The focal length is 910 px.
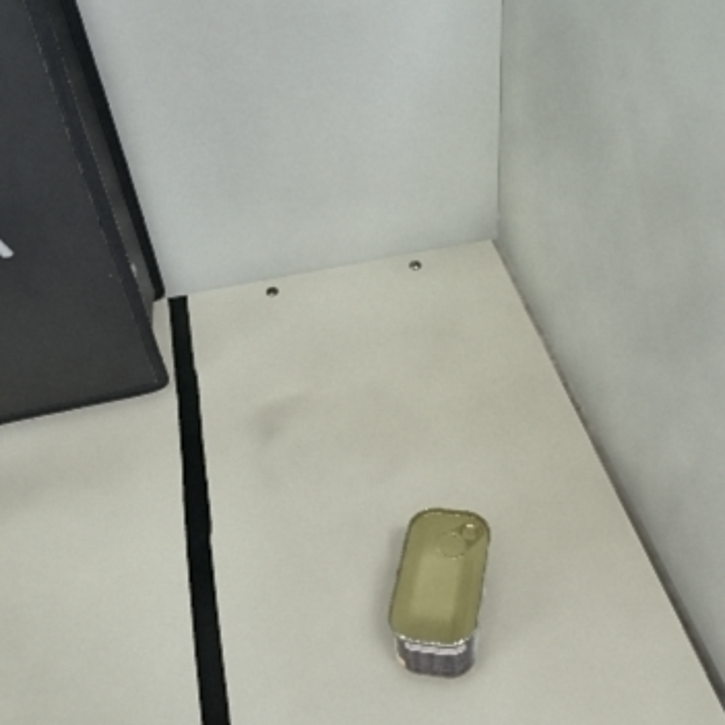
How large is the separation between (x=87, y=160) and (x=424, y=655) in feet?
1.301

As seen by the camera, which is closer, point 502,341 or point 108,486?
point 108,486

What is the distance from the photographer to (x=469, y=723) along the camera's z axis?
54.9 cm

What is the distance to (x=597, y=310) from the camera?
2.157 feet

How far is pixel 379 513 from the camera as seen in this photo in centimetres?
67.3

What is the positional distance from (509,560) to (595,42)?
1.141ft

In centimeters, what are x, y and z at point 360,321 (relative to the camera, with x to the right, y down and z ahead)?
(0.0, -3.7, 83.4)

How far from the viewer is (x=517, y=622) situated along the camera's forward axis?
23.46 inches

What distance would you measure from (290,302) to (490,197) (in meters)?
0.216

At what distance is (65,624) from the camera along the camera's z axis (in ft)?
2.066

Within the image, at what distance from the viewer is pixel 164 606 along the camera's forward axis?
633 millimetres

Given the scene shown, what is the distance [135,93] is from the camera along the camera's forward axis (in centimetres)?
74.7

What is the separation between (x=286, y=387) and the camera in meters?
0.780

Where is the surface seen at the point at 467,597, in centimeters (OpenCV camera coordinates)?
(6.6, 14.7, 56.0)

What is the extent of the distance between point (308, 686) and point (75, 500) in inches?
9.77
